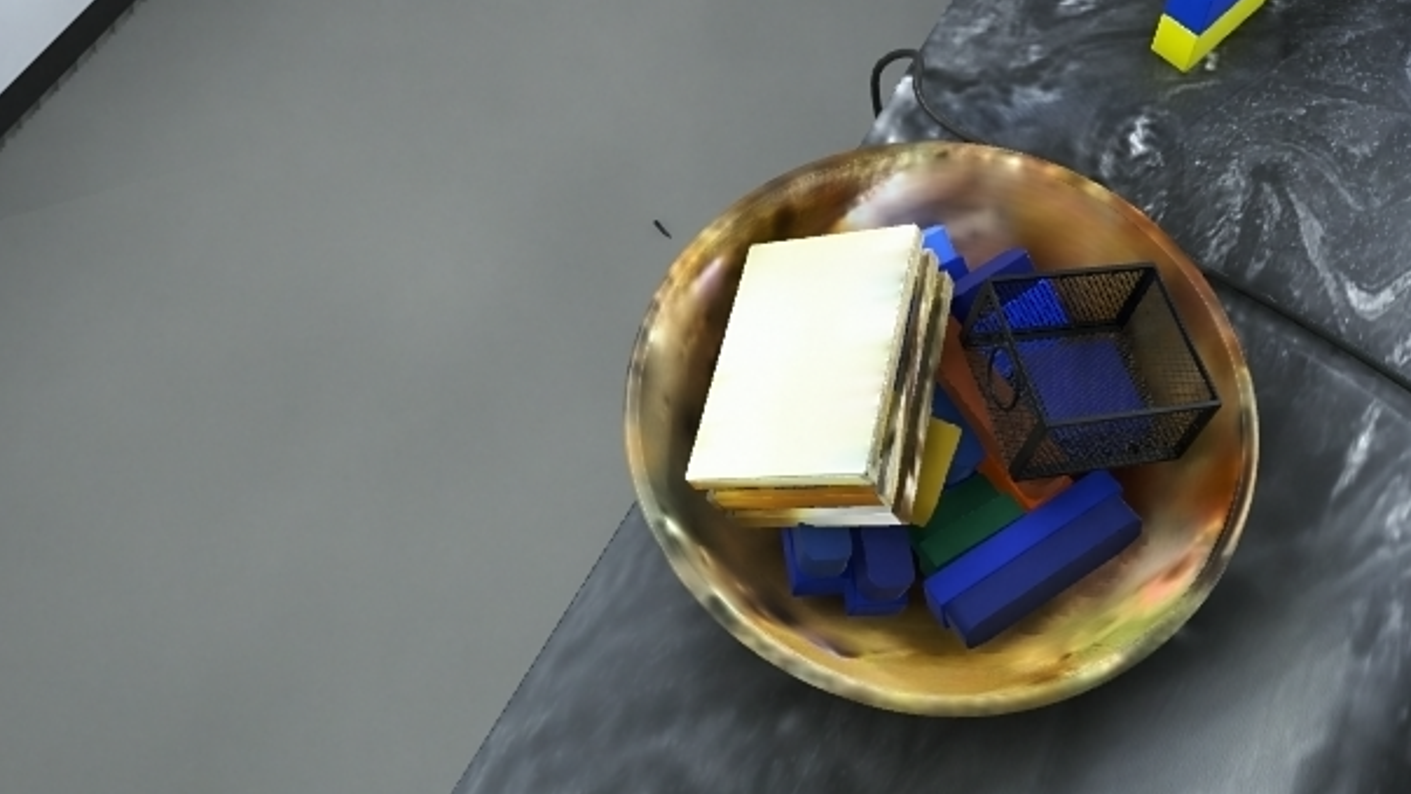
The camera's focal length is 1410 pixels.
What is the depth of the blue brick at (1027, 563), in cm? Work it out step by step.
Real span ≈ 12.7 cm
Opposite edges: (938, 622), (1124, 501)
Span in the image = √((1124 − 938)² + (622 − 501)²) = 222 px
Distance from the camera = focal length × real span ÷ span in the image = 1410 × 12.7 ÷ 222 = 80.7 cm
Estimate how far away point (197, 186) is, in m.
2.13
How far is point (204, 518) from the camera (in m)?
1.88
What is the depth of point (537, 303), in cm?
204.2
